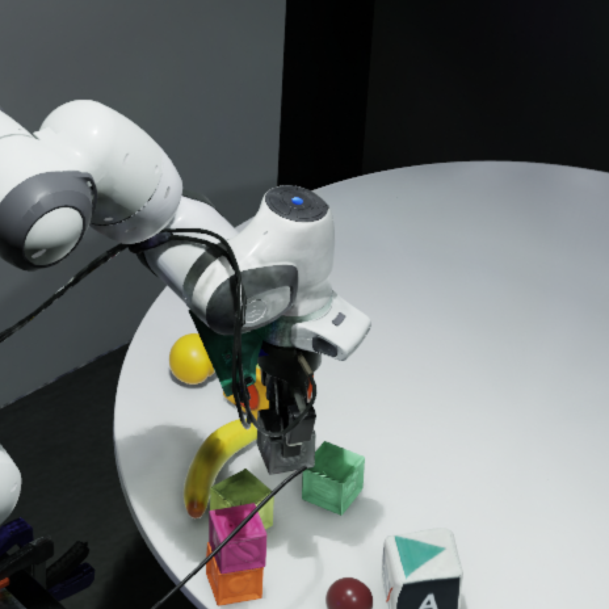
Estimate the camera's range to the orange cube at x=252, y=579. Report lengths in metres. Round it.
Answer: Looks like 4.5 metres.
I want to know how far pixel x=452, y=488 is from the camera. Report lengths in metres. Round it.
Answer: Close to 4.6 metres.
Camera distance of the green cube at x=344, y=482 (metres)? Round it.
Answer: Roughly 4.5 metres from the viewpoint.
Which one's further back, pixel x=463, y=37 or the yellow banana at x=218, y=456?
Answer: It would be pixel x=463, y=37.
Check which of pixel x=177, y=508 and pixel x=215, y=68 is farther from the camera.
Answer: Pixel x=215, y=68 lies farther out.
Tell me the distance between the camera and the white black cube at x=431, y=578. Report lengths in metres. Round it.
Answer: It's 4.4 metres away.
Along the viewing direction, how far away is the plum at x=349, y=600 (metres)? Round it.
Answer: 4.4 metres from the camera.
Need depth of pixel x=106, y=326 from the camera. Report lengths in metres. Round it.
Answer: Close to 5.8 metres.
